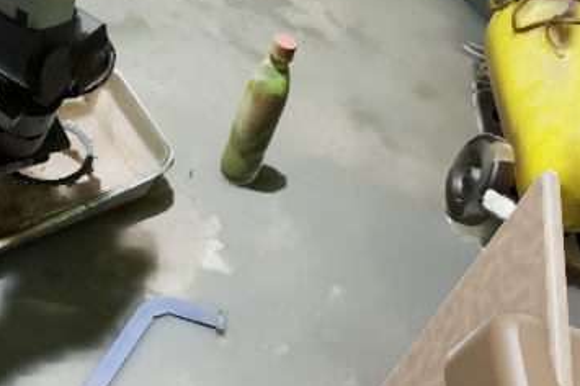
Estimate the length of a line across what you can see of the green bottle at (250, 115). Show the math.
Physical size ≈ 5.7 cm
Edges: (236, 111), (277, 124)
Apparent size = √((277 - 236)² + (124 - 111)²) = 43 px
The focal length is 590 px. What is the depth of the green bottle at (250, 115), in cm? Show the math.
Distance = focal length · physical size / apparent size = 590 · 5.7 / 43 = 78.2 cm
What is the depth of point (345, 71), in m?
1.18
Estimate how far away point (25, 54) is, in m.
0.47
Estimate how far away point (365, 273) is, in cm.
88.0
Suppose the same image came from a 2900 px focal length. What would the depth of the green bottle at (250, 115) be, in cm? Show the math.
Distance = focal length · physical size / apparent size = 2900 · 5.7 / 43 = 384.4 cm
